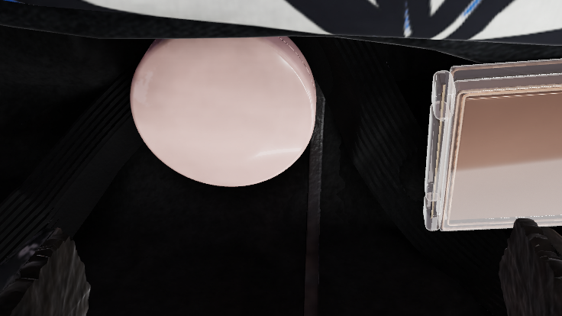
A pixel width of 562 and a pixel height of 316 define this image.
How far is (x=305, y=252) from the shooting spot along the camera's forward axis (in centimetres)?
20.4

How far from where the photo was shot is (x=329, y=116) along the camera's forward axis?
207 mm

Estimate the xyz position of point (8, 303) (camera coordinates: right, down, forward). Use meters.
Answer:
(-0.038, 0.020, 0.086)

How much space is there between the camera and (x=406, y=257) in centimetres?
20.4

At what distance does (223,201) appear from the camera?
8.56 inches

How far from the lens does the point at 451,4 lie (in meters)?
0.103

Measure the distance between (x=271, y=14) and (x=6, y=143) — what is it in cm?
14.5

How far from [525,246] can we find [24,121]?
0.175 metres

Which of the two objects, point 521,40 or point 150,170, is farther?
point 150,170

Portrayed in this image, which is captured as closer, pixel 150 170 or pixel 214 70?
pixel 214 70

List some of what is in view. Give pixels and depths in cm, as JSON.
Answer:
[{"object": "pink round cosmetic compact", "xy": [188, 116], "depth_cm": 18.7}, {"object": "brown square cosmetic compact", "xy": [550, 140], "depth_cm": 15.9}]

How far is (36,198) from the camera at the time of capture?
18.5 centimetres

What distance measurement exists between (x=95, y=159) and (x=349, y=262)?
0.296 feet

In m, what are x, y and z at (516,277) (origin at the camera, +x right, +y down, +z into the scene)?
(0.042, 0.021, 0.105)

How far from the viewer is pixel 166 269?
201 mm

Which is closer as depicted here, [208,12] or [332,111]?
[208,12]

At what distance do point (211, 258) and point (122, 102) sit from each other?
0.061 meters

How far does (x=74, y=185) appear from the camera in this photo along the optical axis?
0.192 m
